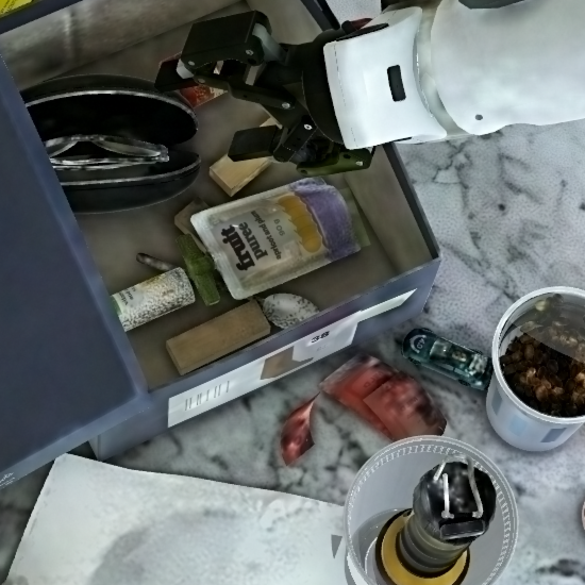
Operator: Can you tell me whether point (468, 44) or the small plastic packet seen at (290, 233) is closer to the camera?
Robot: point (468, 44)
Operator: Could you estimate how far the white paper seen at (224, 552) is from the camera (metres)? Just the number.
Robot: 1.31
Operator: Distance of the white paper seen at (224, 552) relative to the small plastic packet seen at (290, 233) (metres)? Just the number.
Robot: 0.24
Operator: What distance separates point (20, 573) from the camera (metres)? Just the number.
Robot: 1.30
